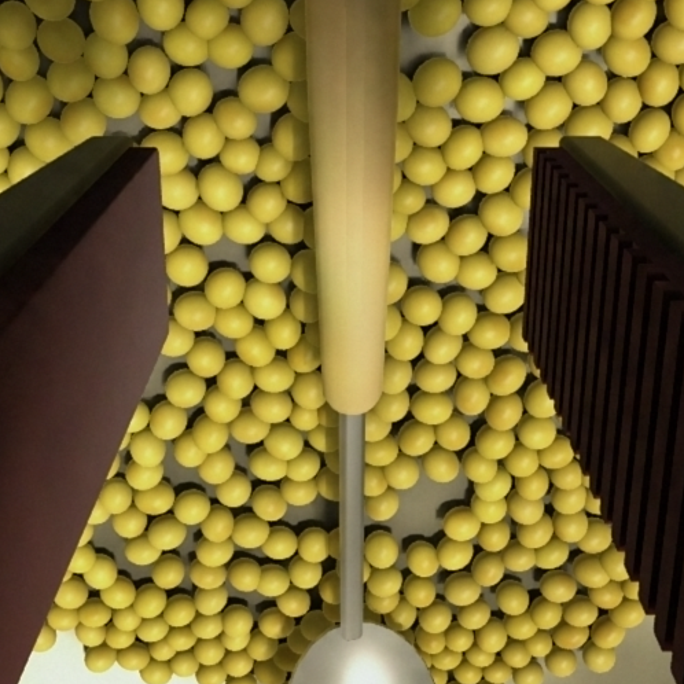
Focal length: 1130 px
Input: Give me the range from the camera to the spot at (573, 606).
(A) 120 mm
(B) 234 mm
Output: B
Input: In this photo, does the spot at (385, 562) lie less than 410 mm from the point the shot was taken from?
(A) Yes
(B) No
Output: A
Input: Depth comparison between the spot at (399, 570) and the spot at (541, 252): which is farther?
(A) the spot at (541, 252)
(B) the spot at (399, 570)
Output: B
